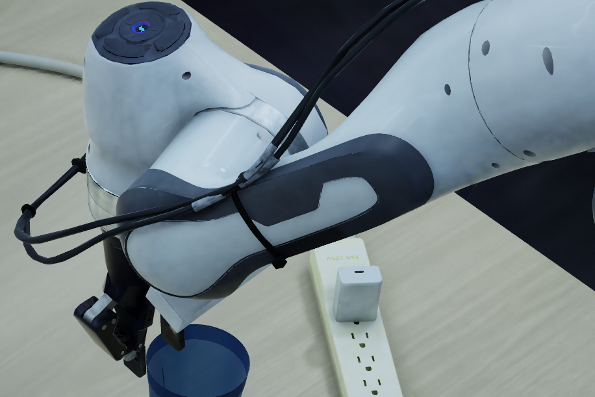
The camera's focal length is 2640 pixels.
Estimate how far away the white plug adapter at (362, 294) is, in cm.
235.9
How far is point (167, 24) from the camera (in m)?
1.826
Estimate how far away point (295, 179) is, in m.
1.704
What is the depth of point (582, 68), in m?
1.590
